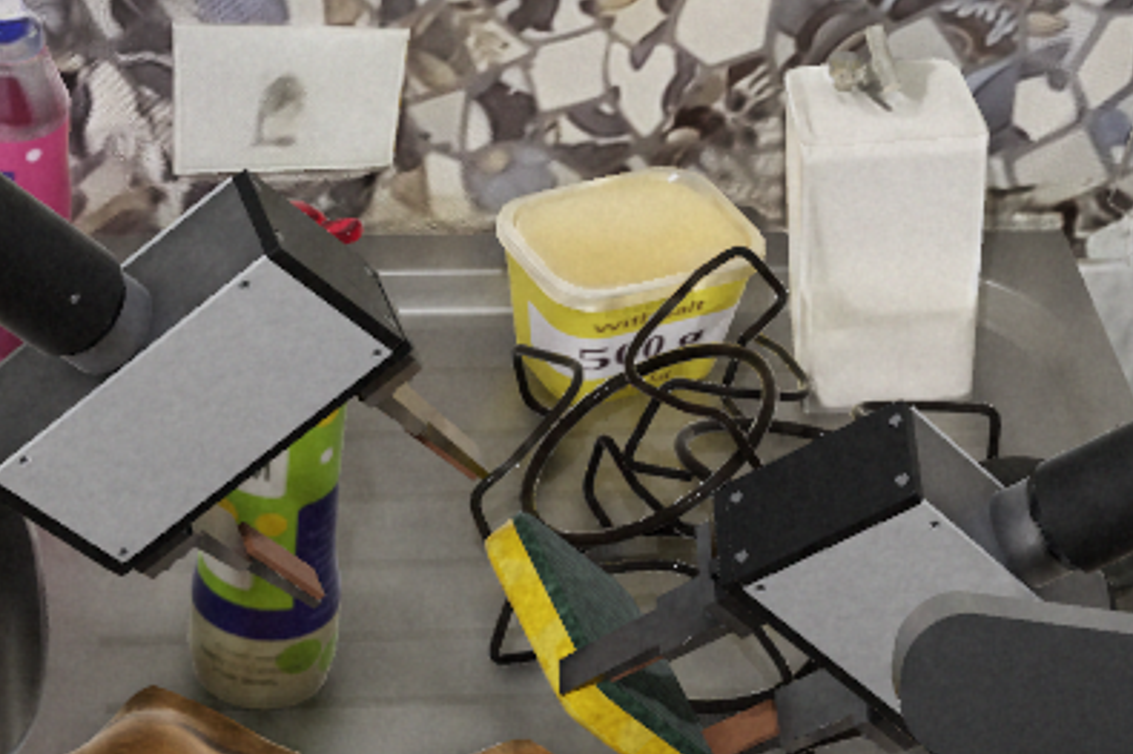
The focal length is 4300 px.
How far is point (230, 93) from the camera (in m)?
2.13
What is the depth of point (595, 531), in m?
2.04
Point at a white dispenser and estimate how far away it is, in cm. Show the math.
Position in the image: (876, 147)
Opposite edges: (789, 219), (983, 219)
Apparent span = 983 − 789 = 194 px
Physical span ≈ 9.6 cm
Distance from the camera = focal length × physical span / apparent span = 4300 × 9.6 / 194 = 212.8 cm
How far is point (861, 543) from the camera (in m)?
1.51
